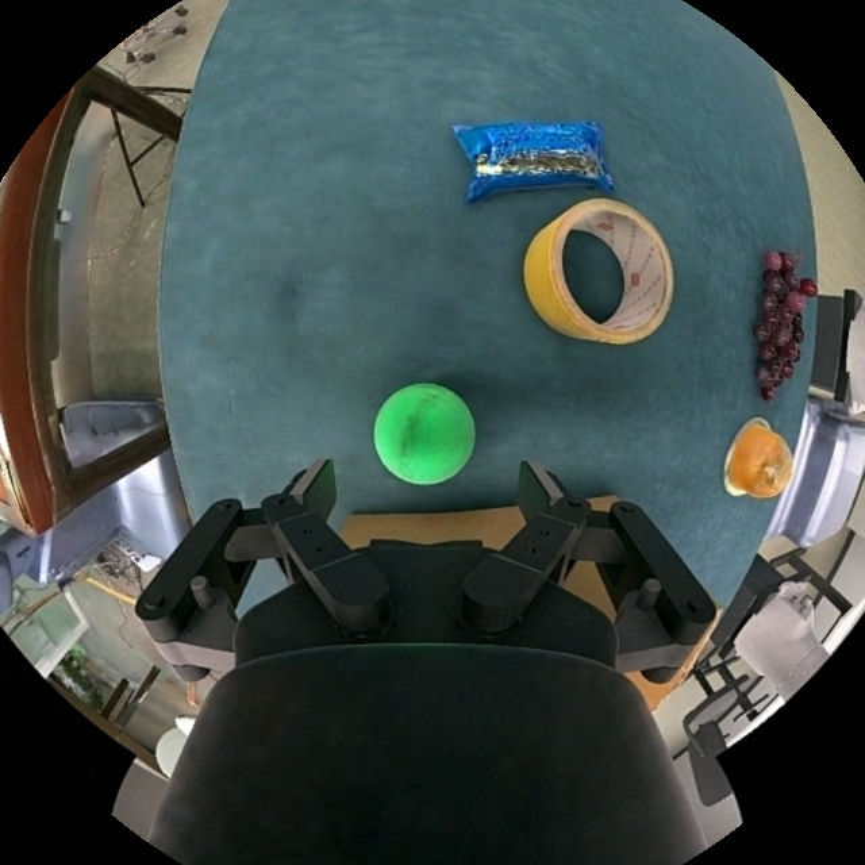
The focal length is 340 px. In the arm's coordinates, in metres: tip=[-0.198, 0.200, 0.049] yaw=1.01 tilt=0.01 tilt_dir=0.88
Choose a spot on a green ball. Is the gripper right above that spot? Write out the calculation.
Green ball: pixel (421, 427)
Going straight down, the gripper lands at: (426, 450)
Gap right in the image ≈ -0.003 m
Gap up in the image ≈ 0.012 m
Image right, in the arm's axes = (cos(yaw), sin(yaw)) = (cos(1.01), sin(1.01)) = (0.532, 0.847)
Image up, in the arm's axes = (-sin(yaw), cos(yaw)) = (-0.847, 0.532)
Move = gap right × image right + gap up × image up = -0.003 × (0.532, 0.847) + 0.012 × (-0.847, 0.532) = (-0.012, 0.004) m
Target = tip + move = (-0.198, 0.200) + (-0.012, 0.004) = (-0.210, 0.204) m
Distance to move = √((-0.012)² + 0.004²) = 0.013 m
Lined up (within 0.02 m)? 0.013 < 0.02, so yes
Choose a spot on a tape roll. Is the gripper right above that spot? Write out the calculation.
Tape roll: pixel (634, 257)
Going straight down, the gripper lands at: (426, 450)
Gap right in the image ≈ 0.145 m
Gap up in the image ≈ 0.128 m
Image right, in the arm's axes = (cos(yaw), sin(yaw)) = (cos(1.01), sin(1.01)) = (0.532, 0.847)
Image up, in the arm's axes = (-sin(yaw), cos(yaw)) = (-0.847, 0.532)
Move = gap right × image right + gap up × image up = 0.145 × (0.532, 0.847) + 0.128 × (-0.847, 0.532) = (-0.031, 0.191) m
Target = tip + move = (-0.198, 0.200) + (-0.031, 0.191) = (-0.229, 0.391) m
Distance to move = √((-0.031)² + 0.191²) = 0.193 m
Lined up (within 0.02 m)? 0.193 ≥ 0.02, so no
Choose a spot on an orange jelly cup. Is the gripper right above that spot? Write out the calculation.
Orange jelly cup: pixel (769, 454)
Going straight down, the gripper lands at: (426, 450)
Gap right in the image ≈ 0.330 m
Gap up in the image ≈ -0.015 m
Image right, in the arm's axes = (cos(yaw), sin(yaw)) = (cos(1.01), sin(1.01)) = (0.532, 0.847)
Image up, in the arm's axes = (-sin(yaw), cos(yaw)) = (-0.847, 0.532)
Move = gap right × image right + gap up × image up = 0.330 × (0.532, 0.847) + (-0.015) × (-0.847, 0.532) = (0.188, 0.272) m
Target = tip + move = (-0.198, 0.200) + (0.188, 0.272) = (-0.010, 0.472) m
Distance to move = √(0.188² + 0.272²) = 0.331 m
Lined up (within 0.02 m)? 0.331 ≥ 0.02, so no
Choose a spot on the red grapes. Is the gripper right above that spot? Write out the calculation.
Red grapes: pixel (780, 342)
Going straight down, the gripper lands at: (426, 450)
Gap right in the image ≈ 0.327 m
Gap up in the image ≈ 0.093 m
Image right, in the arm's axes = (cos(yaw), sin(yaw)) = (cos(1.01), sin(1.01)) = (0.532, 0.847)
Image up, in the arm's axes = (-sin(yaw), cos(yaw)) = (-0.847, 0.532)
Move = gap right × image right + gap up × image up = 0.327 × (0.532, 0.847) + 0.093 × (-0.847, 0.532) = (0.095, 0.326) m
Target = tip + move = (-0.198, 0.200) + (0.095, 0.326) = (-0.103, 0.526) m
Distance to move = √(0.095² + 0.326²) = 0.340 m
Lined up (within 0.02 m)? 0.340 ≥ 0.02, so no
